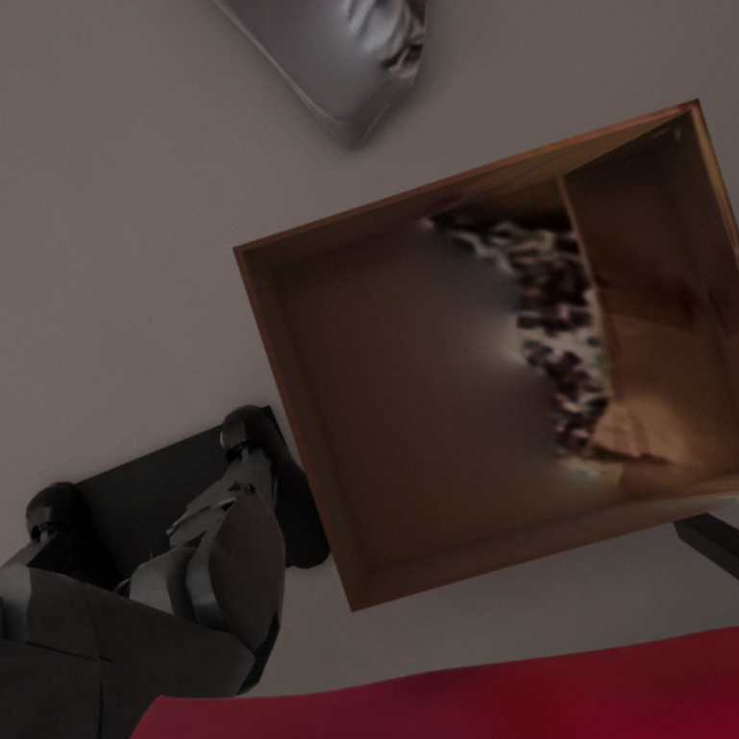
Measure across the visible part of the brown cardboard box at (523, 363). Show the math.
True span ≈ 31.2 cm
Opposite edges: (465, 172), (579, 546)
Span in the image = √((579 - 465)² + (546 - 172)²) = 391 px
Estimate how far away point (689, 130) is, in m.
0.535
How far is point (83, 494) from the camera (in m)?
0.825
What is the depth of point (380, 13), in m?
0.709
